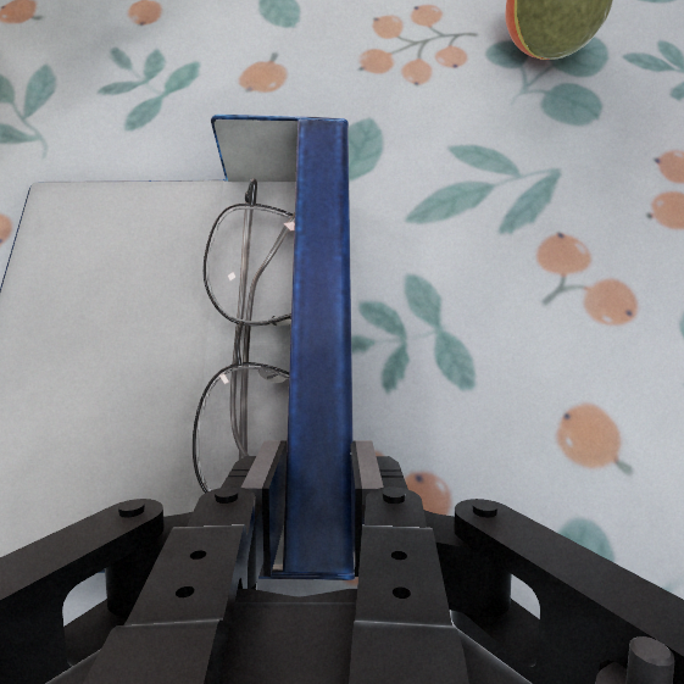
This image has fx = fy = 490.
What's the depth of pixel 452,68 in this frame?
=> 26.7 cm
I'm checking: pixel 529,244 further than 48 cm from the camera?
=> no
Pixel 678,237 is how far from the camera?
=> 22.6 cm
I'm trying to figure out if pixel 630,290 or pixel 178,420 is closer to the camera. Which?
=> pixel 178,420
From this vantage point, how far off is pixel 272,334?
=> 19.0 cm
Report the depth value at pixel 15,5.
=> 28.3 cm
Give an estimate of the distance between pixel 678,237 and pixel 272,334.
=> 19.0 cm
